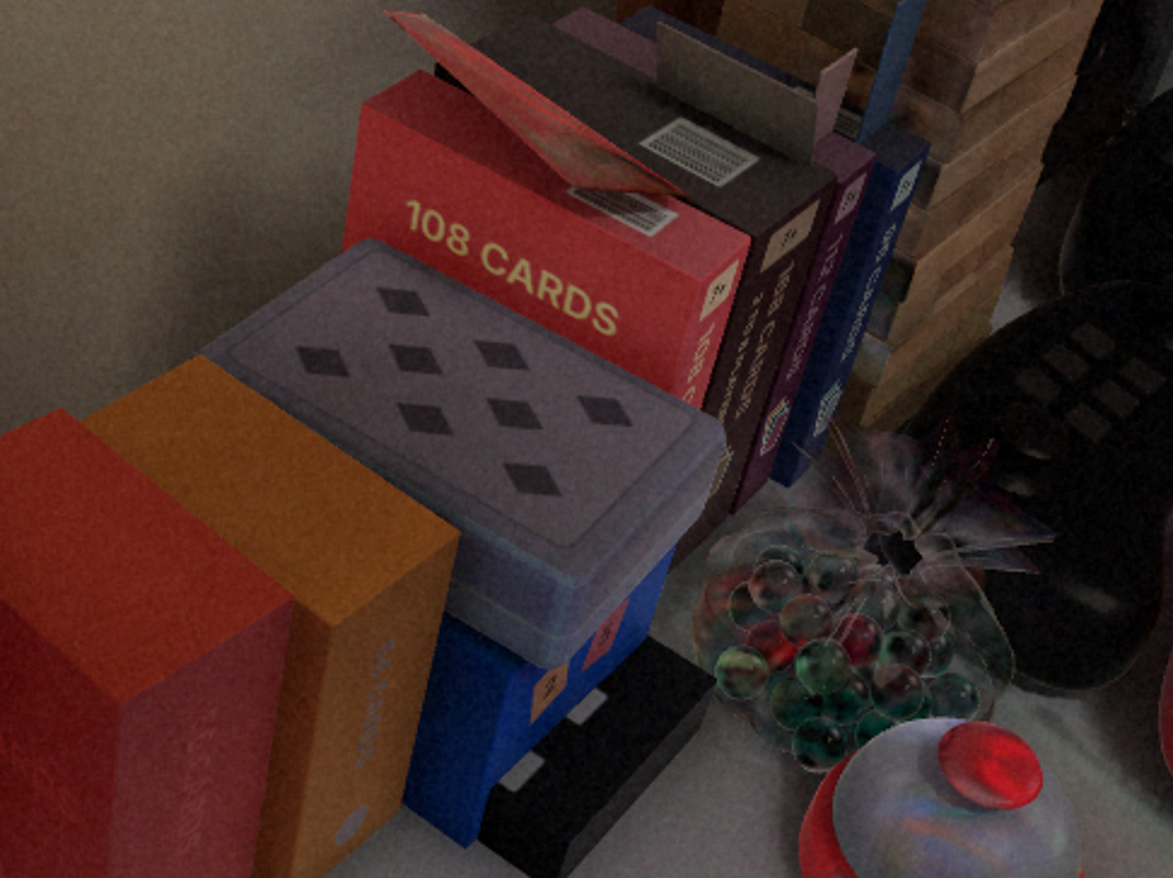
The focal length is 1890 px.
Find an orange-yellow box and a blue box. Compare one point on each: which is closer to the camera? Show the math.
Orange-yellow box: pixel (353, 587), depth ≈ 35.5 cm
Blue box: pixel (467, 741), depth ≈ 40.3 cm
Compare the depths: 35.5 < 40.3
Answer: orange-yellow box
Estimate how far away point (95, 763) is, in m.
0.34
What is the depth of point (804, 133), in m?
0.44
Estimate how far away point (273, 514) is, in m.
0.37
